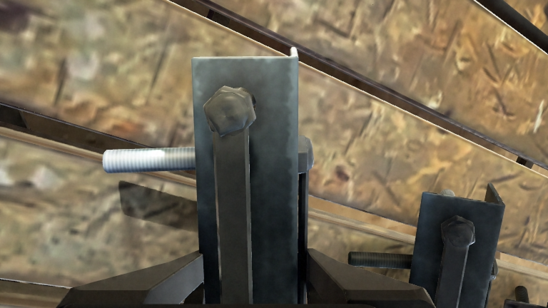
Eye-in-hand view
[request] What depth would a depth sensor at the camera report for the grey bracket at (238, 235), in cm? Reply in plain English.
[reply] The grey bracket at (238, 235) sits about 14.4 cm away.
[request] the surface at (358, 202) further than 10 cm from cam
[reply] yes
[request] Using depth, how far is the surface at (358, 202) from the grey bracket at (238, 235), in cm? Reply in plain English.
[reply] That's roughly 10.5 cm.
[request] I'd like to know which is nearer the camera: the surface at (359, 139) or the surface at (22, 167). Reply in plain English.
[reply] The surface at (22, 167), it seems.
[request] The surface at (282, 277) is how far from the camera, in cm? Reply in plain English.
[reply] About 16.6 cm.
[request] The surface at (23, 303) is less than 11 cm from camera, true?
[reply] no
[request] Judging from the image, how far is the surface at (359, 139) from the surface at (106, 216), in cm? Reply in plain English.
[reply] Roughly 11.6 cm.
